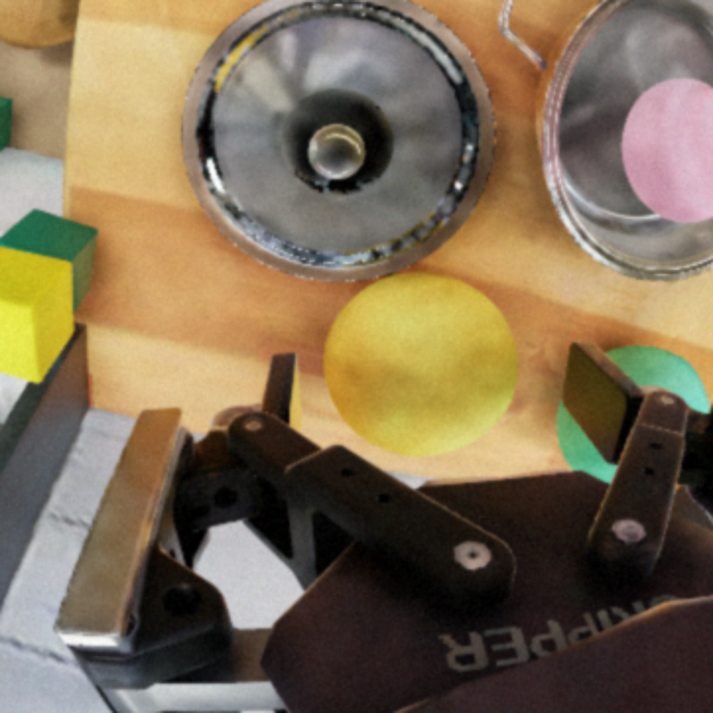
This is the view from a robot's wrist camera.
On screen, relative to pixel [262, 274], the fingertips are lower.
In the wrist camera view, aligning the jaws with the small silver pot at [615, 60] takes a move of 60 millimeters right and 98 millimeters up.
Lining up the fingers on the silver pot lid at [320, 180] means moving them 35 millimeters left and 52 millimeters up.
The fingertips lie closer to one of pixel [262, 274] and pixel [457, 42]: pixel [262, 274].
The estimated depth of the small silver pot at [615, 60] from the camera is 143 millimeters.
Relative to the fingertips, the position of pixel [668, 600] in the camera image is lower.
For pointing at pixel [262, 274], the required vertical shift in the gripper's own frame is up.
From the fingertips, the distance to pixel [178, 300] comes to 99 millimeters.
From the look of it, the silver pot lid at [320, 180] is 167 millimeters from the camera.
